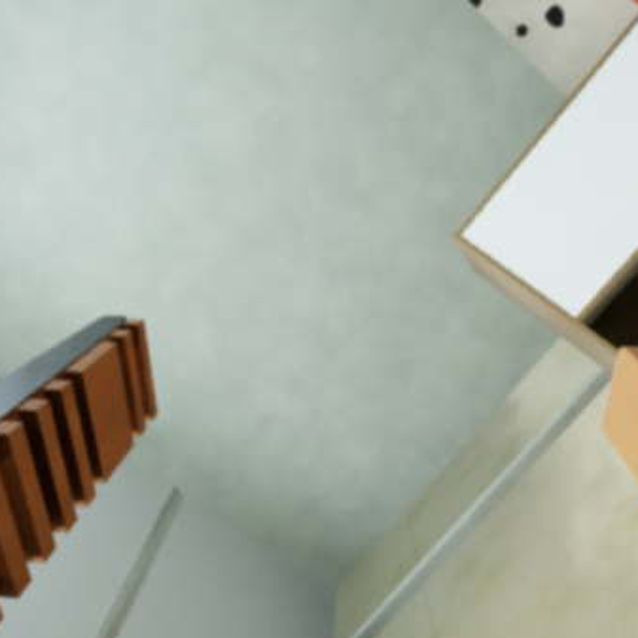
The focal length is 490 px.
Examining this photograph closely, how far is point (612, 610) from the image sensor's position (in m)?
1.244

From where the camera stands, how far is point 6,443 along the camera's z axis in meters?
0.048

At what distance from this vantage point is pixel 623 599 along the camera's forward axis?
1.236 metres

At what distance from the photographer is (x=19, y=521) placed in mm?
50

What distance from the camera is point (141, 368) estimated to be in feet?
0.241

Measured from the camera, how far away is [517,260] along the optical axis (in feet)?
4.135

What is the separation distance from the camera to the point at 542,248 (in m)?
1.236
